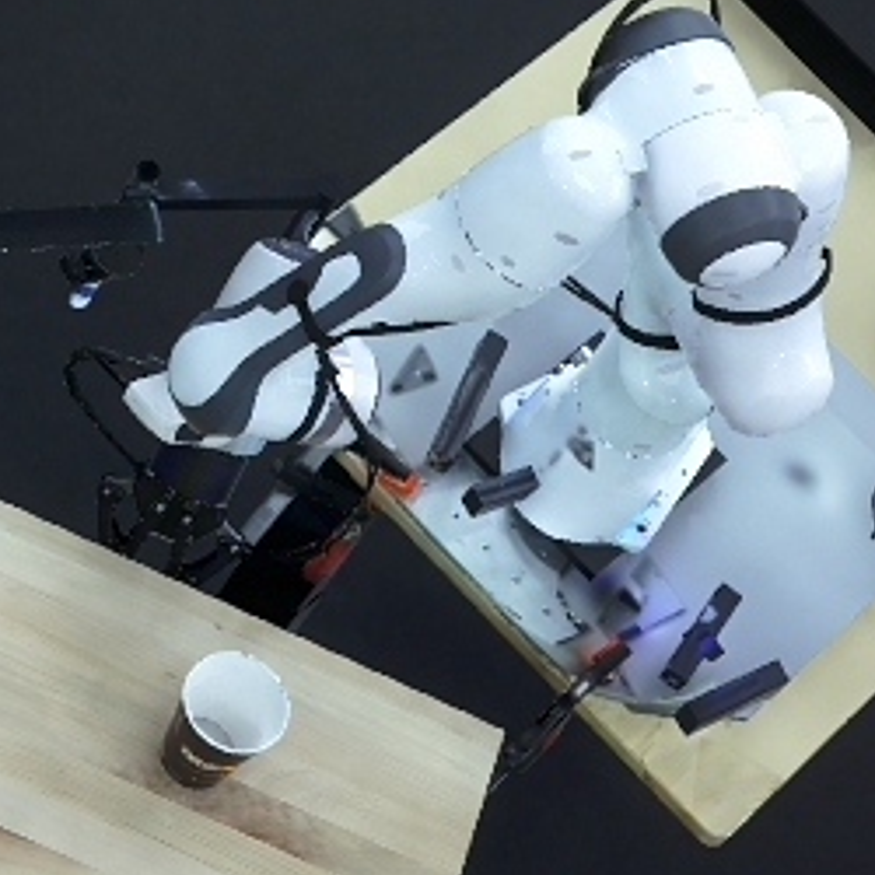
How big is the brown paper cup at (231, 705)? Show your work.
Real size ≈ 11.7 cm
Opposite edges: (161, 756), (273, 675)
Apparent size = √((273 - 161)² + (756 - 675)²) = 138 px
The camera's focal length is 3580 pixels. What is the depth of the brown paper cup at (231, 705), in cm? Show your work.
Distance = focal length · real size / apparent size = 3580 · 11.7 / 138 = 303.5 cm
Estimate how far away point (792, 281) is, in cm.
285.4
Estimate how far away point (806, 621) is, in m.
3.329
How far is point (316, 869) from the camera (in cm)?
293.8
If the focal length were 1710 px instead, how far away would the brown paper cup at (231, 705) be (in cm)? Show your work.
Distance = focal length · real size / apparent size = 1710 · 11.7 / 138 = 145.0 cm
